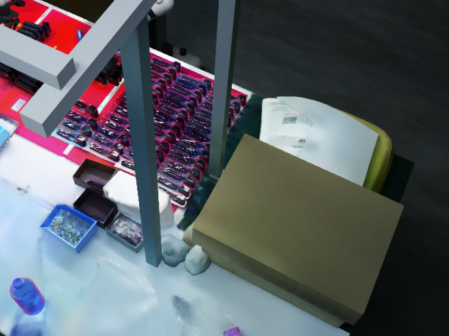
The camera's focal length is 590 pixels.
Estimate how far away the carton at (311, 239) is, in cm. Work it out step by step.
Actual size ≈ 50.5 cm
Endpoints: (210, 194), (379, 270)
Apparent size = √((379 − 210)² + (270 − 194)²) = 185 px
Depth = focal length × actual size ÷ apparent size = 590 × 50.5 ÷ 185 = 161.1 cm
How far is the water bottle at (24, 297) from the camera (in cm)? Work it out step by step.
Actual size ≈ 7.7 cm
Endpoints: (17, 304), (37, 287)
Apparent size = √((37 − 17)² + (304 − 287)²) = 26 px
Depth = focal length × actual size ÷ apparent size = 590 × 7.7 ÷ 26 = 174.7 cm
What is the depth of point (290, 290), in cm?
164.2
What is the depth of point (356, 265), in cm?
160.3
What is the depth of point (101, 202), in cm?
217.2
